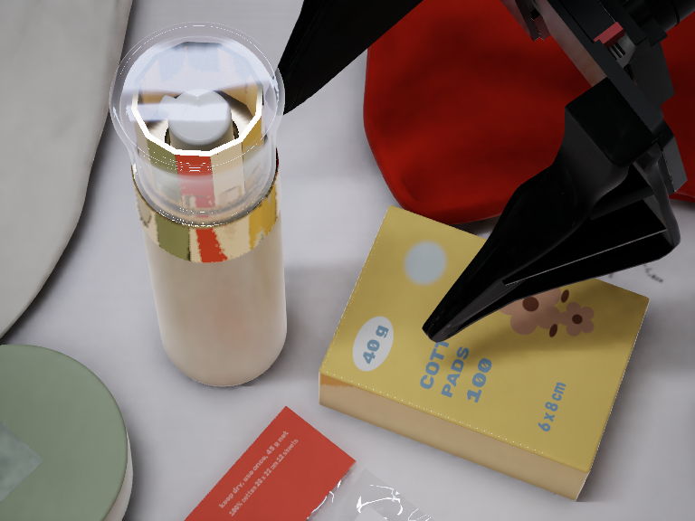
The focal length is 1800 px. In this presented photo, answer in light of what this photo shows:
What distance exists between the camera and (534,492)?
1.965 feet

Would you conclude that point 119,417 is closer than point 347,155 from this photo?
Yes

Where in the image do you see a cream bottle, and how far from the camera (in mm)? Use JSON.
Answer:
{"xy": [190, 269], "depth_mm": 523}

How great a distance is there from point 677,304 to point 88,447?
21.0 centimetres

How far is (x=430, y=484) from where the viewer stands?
599 millimetres

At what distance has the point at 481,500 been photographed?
1.960 ft

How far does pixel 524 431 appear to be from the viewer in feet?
1.882

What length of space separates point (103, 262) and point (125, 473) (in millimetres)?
91

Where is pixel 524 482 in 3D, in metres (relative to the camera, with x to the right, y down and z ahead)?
(0.059, 0.074, 0.600)

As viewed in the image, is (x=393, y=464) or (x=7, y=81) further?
(x=7, y=81)

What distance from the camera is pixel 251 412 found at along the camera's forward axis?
60.9cm

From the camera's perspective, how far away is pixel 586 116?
1.515 ft

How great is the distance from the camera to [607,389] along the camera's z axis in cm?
58.0

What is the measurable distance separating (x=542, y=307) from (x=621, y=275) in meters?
0.053

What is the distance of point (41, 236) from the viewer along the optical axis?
619mm

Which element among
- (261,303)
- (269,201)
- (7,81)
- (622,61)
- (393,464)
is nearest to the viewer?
(622,61)

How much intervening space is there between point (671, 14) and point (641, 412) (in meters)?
0.158

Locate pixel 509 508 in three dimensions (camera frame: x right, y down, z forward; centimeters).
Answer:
(5.4, 8.2, 59.7)
